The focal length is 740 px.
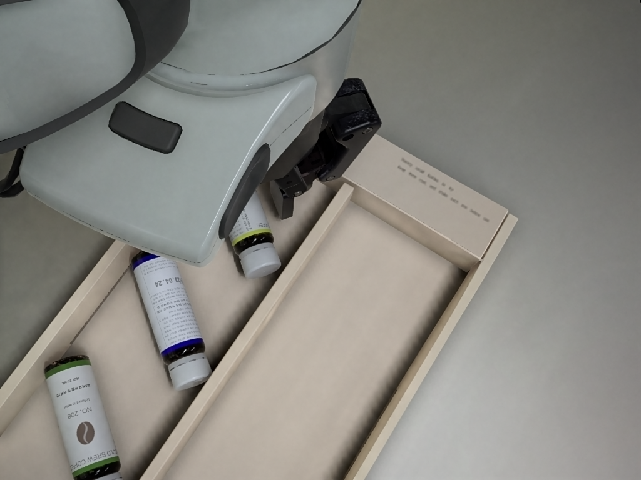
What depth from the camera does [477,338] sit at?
1.440 feet

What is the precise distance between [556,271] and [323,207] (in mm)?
149

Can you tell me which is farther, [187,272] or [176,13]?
[187,272]

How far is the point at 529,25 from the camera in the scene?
516 millimetres

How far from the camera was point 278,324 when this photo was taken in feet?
1.409

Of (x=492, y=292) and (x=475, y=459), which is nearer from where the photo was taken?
(x=475, y=459)

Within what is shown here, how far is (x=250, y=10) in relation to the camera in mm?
191

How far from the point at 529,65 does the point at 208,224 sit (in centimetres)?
35.4

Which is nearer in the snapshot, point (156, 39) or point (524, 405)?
point (156, 39)

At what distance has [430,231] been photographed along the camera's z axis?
432mm

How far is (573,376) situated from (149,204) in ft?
1.010

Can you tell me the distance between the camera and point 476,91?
1.622ft

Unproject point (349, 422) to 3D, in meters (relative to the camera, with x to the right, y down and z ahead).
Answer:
(0.016, 0.102, 0.415)

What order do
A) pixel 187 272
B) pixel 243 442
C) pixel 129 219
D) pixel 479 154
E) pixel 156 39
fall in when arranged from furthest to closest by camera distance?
pixel 479 154 > pixel 187 272 > pixel 243 442 > pixel 129 219 > pixel 156 39

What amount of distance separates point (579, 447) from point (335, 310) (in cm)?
15.9

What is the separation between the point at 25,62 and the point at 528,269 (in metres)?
0.364

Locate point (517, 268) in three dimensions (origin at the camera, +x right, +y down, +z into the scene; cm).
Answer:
(12.1, 1.7, 45.6)

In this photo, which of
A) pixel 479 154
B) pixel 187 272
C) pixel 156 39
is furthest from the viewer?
pixel 479 154

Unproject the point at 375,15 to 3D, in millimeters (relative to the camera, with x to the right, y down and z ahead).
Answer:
(38, -154, 507)

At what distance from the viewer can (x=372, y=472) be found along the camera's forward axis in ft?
1.341

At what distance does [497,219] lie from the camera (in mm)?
434

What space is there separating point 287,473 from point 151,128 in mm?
245

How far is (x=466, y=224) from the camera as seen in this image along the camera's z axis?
0.432m
